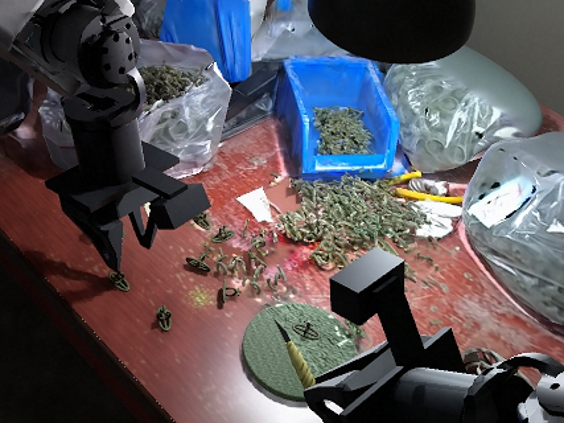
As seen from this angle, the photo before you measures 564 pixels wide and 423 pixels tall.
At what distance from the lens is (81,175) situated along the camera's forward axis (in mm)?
641

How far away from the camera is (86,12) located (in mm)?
559

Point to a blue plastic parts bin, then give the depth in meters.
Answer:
[352,90], 1.010 meters

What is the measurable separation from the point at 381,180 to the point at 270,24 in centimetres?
29.2

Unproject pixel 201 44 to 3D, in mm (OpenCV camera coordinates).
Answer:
(-107, -222, 961)

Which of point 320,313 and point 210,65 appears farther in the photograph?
point 210,65

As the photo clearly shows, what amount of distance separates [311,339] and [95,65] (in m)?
0.332

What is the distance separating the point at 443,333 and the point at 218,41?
1.975 ft

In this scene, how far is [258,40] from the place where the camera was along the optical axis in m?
1.036

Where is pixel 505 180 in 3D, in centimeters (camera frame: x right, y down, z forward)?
(25.3, -3.5, 82.7)

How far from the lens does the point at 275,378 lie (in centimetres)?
67.6

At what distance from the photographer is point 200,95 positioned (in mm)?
818

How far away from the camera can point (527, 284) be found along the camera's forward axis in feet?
2.560

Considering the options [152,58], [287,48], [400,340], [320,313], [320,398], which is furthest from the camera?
[287,48]

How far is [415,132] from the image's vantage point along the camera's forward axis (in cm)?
89.7

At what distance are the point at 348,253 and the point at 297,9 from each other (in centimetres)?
38.1

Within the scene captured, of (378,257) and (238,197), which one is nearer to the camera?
(378,257)

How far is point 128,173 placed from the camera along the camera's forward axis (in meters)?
0.629
